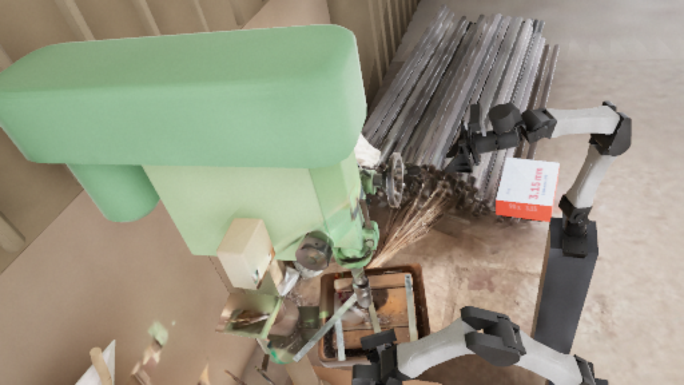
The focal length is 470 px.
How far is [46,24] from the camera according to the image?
3.953ft

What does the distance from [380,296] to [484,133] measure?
61.0 cm

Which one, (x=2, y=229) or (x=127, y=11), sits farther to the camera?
(x=127, y=11)

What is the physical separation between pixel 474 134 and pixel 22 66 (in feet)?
3.552

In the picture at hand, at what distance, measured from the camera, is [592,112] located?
1.229 m

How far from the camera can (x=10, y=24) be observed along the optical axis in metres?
1.121

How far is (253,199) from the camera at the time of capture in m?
1.091

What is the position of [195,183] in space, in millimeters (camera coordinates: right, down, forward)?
(-338, -20, 1097)

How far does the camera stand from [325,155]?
85.6cm

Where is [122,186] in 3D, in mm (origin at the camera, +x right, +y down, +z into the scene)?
(-538, -15, 1161)

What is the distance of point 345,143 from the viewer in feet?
2.825

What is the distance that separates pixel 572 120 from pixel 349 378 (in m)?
1.457

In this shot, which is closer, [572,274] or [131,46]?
[131,46]

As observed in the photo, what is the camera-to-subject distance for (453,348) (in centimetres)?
98.6

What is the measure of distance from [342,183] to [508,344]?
18.50 inches

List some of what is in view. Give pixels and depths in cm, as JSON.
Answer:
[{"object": "metal strip", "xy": [413, 317], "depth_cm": 142.9}, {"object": "long silver strip", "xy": [344, 309], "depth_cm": 149.3}, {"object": "drill handwheel", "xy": [389, 174], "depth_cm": 111.6}, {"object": "straw broom", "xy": [412, 230], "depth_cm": 265.8}, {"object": "green drill press", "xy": [287, 124], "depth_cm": 81.8}]

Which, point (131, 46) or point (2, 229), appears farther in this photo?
point (2, 229)

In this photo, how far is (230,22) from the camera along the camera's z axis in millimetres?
1948
